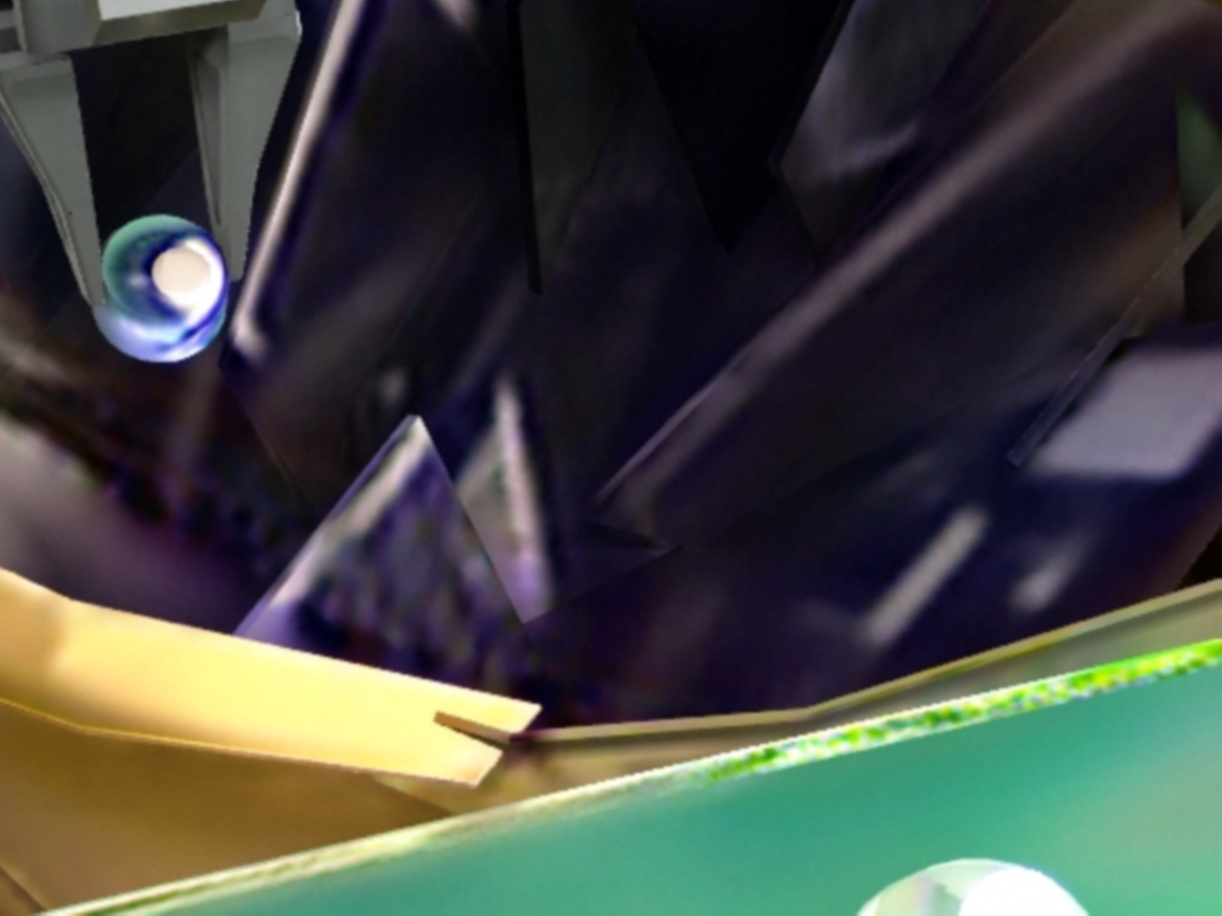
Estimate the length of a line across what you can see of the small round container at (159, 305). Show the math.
Physical size ≈ 3.9 cm
Edges: (151, 361), (172, 217)
Size in pixels = √((172 − 151)² + (361 − 217)²) = 146 px
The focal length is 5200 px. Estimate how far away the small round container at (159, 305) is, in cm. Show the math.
Distance = focal length × physical size / size in pixels = 5200 × 3.9 / 146 = 138.9 cm
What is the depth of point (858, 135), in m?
1.83
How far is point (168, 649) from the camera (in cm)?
147.8
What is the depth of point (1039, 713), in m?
1.40
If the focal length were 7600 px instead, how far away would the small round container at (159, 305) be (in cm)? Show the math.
Distance = focal length × physical size / size in pixels = 7600 × 3.9 / 146 = 203.0 cm
